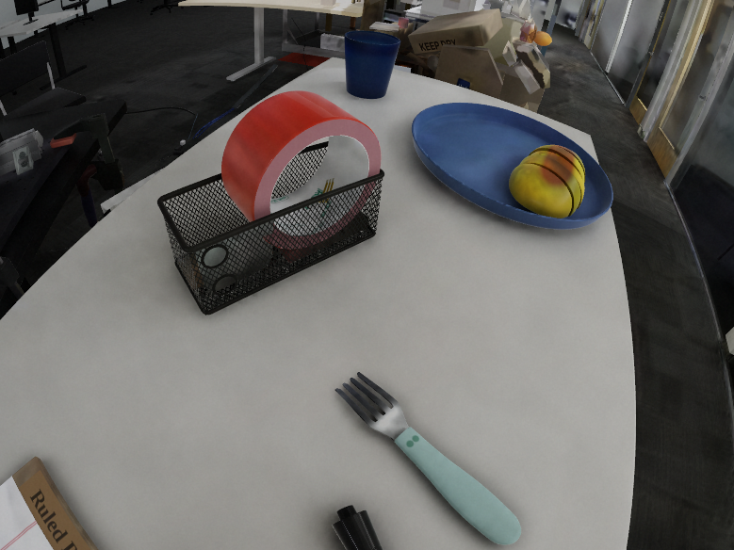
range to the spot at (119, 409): 19.3 cm
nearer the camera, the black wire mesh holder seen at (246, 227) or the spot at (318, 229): the black wire mesh holder seen at (246, 227)
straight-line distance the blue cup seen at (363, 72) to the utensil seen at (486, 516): 49.3 cm
